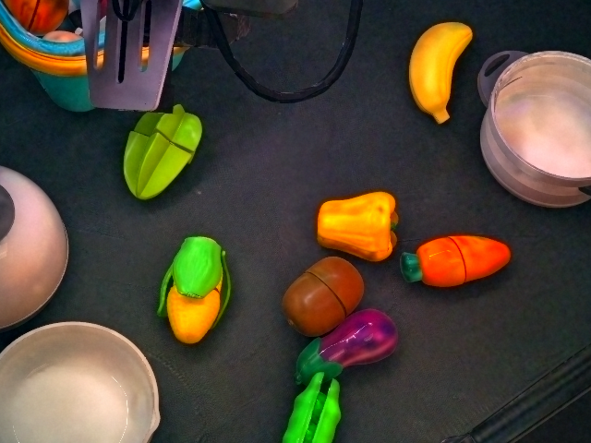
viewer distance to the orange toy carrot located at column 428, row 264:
101.0 cm.
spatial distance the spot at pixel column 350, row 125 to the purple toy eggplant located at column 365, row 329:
19.5 cm.
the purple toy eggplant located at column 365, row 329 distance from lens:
97.1 cm.
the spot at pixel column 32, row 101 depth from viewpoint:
106.6 cm.
